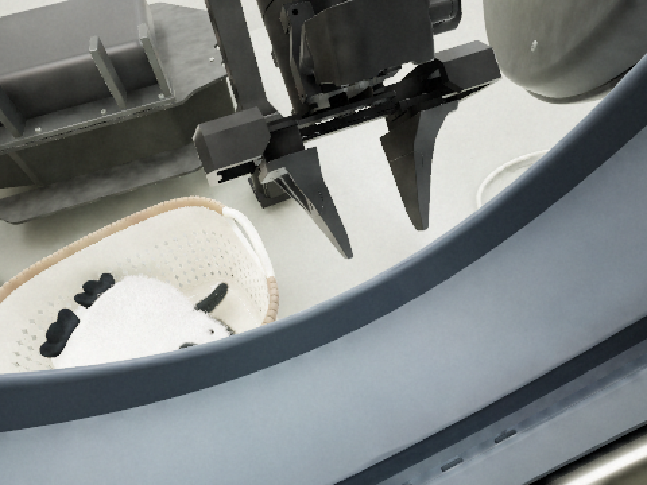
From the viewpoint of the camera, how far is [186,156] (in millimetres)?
646

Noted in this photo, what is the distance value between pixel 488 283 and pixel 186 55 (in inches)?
27.61

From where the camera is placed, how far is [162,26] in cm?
76.5

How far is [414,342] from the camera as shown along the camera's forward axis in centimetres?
15.8

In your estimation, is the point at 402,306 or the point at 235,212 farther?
the point at 235,212

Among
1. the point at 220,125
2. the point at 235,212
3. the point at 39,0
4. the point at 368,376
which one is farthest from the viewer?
the point at 39,0

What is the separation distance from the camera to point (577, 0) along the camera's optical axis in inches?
10.12

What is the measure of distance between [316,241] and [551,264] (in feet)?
1.508

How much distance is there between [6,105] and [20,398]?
1.993 ft

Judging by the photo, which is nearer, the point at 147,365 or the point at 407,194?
the point at 147,365

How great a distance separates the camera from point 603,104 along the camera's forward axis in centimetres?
13.4

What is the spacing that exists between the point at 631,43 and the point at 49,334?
529 mm

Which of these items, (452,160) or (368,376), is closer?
(368,376)

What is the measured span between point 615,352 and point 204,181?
2.193 ft

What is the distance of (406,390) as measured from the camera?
5.84 inches

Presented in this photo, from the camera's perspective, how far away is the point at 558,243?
0.497 ft

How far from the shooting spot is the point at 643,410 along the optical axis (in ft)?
0.395

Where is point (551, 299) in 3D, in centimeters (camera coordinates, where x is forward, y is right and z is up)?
(14.6, 8.3, -2.1)

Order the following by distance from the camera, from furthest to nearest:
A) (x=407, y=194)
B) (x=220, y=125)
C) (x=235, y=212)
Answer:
(x=235, y=212)
(x=407, y=194)
(x=220, y=125)

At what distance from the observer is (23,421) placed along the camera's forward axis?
0.112 m

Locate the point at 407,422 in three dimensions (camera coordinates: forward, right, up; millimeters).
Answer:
(140, 30, -65)

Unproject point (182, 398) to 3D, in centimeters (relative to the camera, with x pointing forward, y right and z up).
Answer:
(14.1, -5.4, -5.9)

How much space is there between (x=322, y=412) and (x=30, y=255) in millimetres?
690
